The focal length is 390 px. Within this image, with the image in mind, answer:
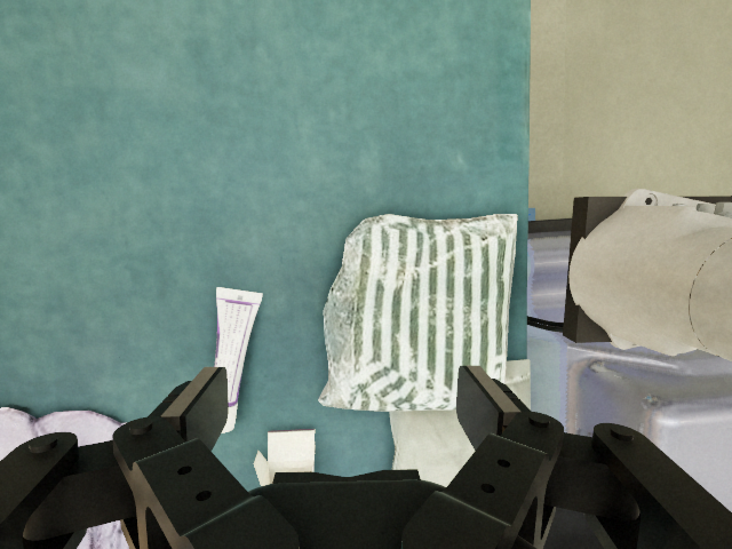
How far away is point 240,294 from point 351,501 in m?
0.397

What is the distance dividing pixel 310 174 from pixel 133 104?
19.6cm

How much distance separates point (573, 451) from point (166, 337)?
45.3 centimetres

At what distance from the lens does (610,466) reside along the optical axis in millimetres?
90

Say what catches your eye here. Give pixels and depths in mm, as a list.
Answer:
- white purple toothpaste tube (241, 307): 444 mm

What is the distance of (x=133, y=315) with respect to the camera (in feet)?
1.452

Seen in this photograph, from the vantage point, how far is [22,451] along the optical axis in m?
0.086

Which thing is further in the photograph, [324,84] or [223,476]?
[324,84]

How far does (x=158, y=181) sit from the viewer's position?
421mm

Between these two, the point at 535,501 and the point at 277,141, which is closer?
the point at 535,501

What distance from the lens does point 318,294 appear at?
1.488 feet

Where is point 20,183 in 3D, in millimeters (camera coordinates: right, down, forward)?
(-368, -97, 412)

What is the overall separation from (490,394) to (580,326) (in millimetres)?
399

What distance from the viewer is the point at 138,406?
1.512ft

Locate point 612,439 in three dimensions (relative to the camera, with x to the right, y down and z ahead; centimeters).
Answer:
(6.0, 4.0, 9.4)

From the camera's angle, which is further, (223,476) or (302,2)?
(302,2)

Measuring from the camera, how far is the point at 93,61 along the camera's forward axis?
39.7cm

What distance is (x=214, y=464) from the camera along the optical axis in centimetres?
7.5
